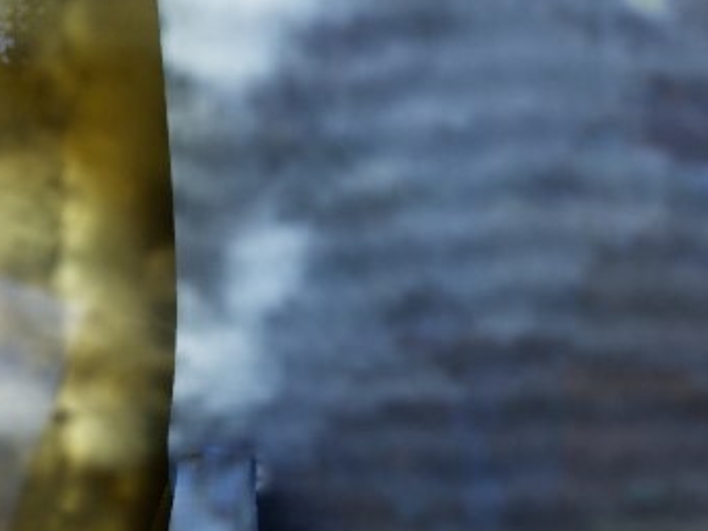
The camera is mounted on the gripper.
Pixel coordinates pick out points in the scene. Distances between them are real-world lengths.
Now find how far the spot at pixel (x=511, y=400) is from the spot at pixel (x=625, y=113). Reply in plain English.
A string stretched from the spot at pixel (x=625, y=113) to the spot at pixel (x=511, y=400) would measure 3.2 cm.
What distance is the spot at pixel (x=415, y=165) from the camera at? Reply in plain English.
The camera depth at the spot at pixel (x=415, y=165) is 13.7 cm.
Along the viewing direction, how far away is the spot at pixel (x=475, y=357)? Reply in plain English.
The spot at pixel (x=475, y=357) sits 14.4 cm from the camera.
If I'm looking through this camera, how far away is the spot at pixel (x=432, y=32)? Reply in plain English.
The camera's distance to the spot at pixel (x=432, y=32) comes out to 13.2 cm.
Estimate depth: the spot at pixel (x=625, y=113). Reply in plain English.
The z-distance from the camera to the spot at pixel (x=625, y=113) is 13.4 cm.
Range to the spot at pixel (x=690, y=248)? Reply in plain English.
The depth of the spot at pixel (x=690, y=248) is 13.8 cm.
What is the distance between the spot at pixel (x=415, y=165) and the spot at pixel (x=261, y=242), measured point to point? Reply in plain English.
The spot at pixel (x=261, y=242) lies at a distance from the spot at pixel (x=415, y=165) of about 1.7 cm.
